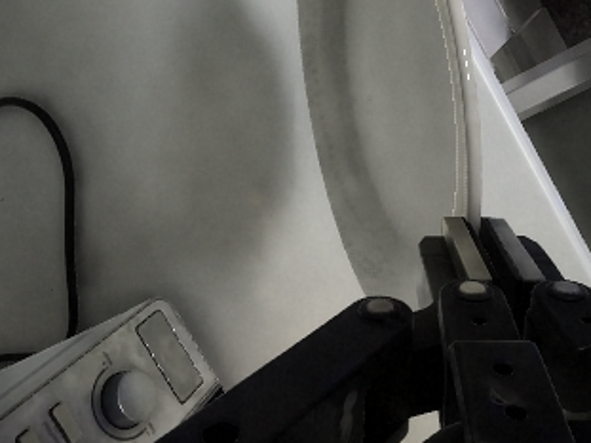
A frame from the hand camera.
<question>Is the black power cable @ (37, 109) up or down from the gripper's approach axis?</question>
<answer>down</answer>
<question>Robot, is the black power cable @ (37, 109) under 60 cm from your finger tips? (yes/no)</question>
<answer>yes</answer>
